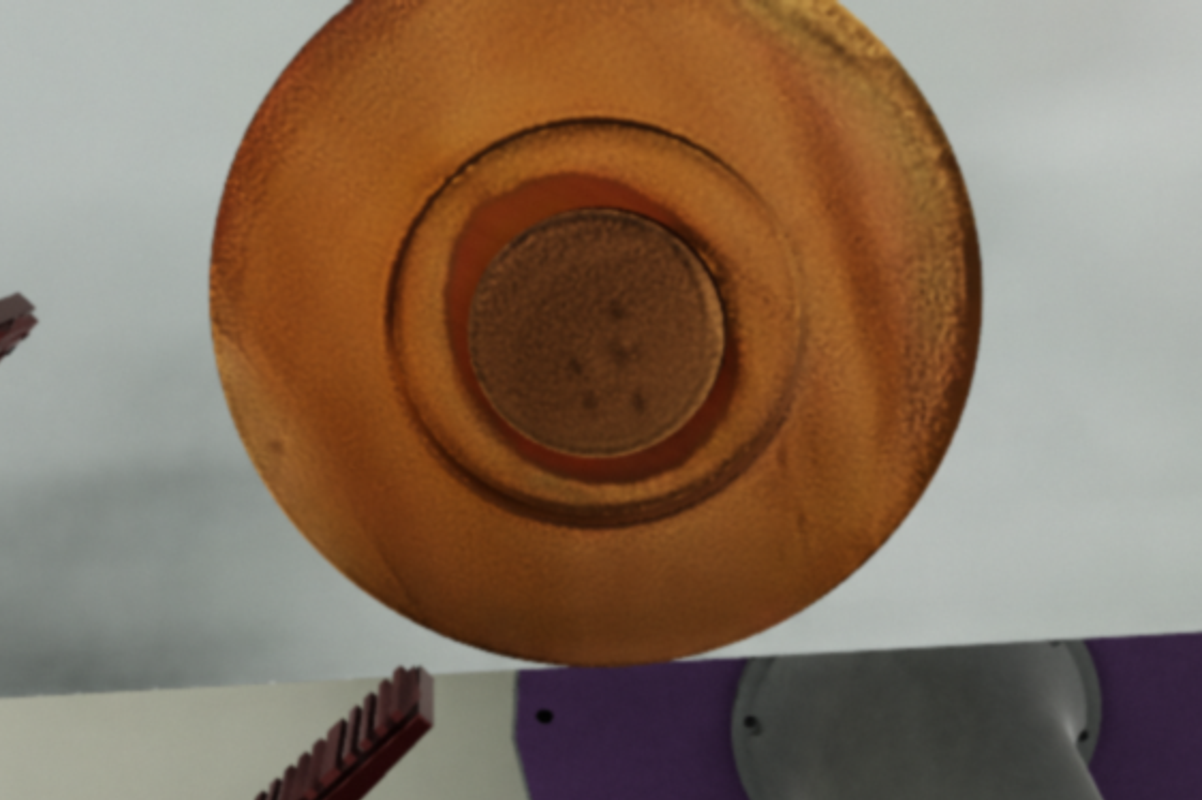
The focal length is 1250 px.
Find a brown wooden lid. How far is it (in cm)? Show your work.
Position in the image: (518, 409)
Endpoints: (212, 333), (981, 333)
Apparent span = 981 - 212 = 769 px
True span ~ 8.0 cm
Distance from the camera = focal length * true span / apparent span = 1250 * 8.0 / 769 = 13.0 cm
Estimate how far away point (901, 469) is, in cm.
13.5
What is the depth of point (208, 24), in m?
0.28
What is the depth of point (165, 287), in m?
0.31
